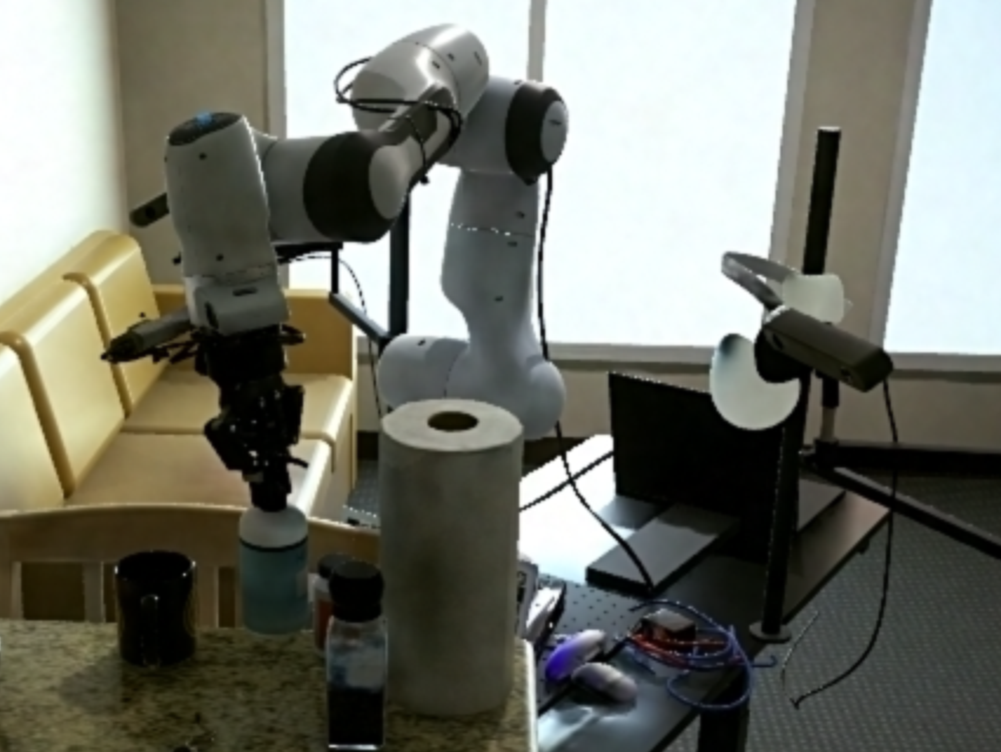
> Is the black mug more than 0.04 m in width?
yes
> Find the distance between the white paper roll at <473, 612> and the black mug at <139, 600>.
0.35 m
